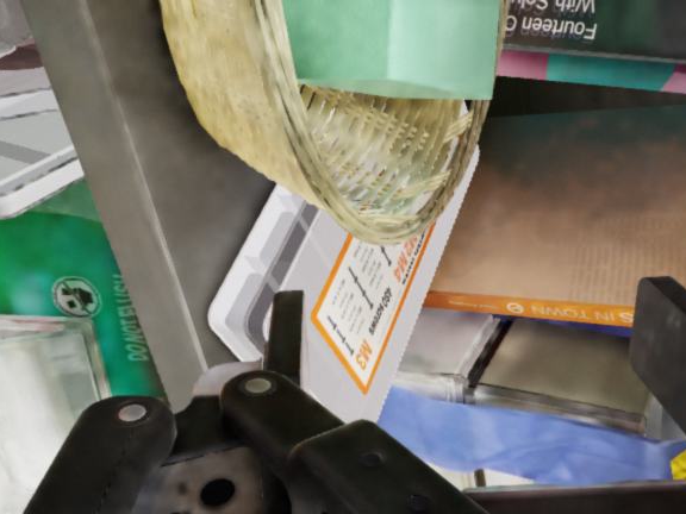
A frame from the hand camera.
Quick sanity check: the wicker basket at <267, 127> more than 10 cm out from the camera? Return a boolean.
true

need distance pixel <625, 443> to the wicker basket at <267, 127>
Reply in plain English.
Just about 19.6 cm.

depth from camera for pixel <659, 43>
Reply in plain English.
Estimated at 28.7 cm.

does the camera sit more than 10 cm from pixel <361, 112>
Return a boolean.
true

